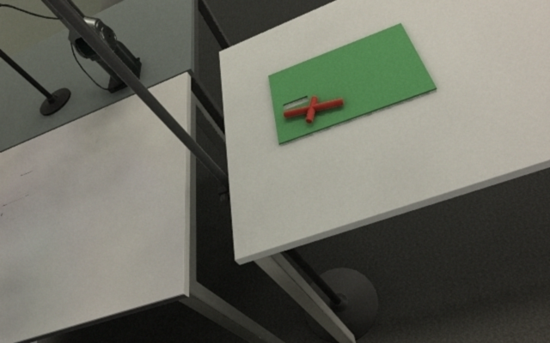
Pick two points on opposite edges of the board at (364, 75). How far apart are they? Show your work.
Physical span ≈ 29.9 cm
Edge pixels: (273, 107), (419, 56)
Span in the image = √((419 − 273)² + (107 − 56)²) = 155 px
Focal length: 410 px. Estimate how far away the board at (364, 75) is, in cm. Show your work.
Depth = focal length × physical span / span in the image = 410 × 29.9 / 155 = 79.1 cm
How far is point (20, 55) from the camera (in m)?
1.608
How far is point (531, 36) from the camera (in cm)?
71.2
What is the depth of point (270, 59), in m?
0.960
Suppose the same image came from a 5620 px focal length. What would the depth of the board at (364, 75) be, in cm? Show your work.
Depth = focal length × physical span / span in the image = 5620 × 29.9 / 155 = 1084.1 cm
